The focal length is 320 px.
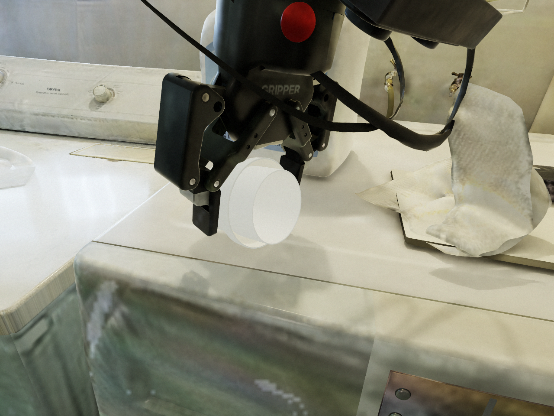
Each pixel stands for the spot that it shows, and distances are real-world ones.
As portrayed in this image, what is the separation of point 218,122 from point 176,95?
0.049 metres

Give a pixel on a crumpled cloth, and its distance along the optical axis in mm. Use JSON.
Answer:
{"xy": [482, 173], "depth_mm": 264}

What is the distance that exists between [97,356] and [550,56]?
1224 mm

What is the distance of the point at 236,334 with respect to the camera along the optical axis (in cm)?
21.1

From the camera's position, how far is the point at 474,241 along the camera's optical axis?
9.51 inches

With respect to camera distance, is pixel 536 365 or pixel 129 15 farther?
pixel 129 15

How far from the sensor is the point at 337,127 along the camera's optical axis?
0.193 m

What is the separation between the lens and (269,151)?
1.361 ft

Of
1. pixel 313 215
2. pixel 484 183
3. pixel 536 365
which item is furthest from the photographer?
pixel 313 215

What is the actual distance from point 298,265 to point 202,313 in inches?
3.09

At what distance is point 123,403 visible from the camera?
0.271 m

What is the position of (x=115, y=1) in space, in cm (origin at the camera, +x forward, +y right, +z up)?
(100.8, -51.3, 65.6)

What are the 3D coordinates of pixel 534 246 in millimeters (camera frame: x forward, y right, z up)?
(278, 225, -34)

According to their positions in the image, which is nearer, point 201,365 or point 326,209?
point 201,365

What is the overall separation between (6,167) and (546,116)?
1.321m

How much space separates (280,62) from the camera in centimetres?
17.0

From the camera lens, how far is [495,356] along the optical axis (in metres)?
0.181

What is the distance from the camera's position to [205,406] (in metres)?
0.255
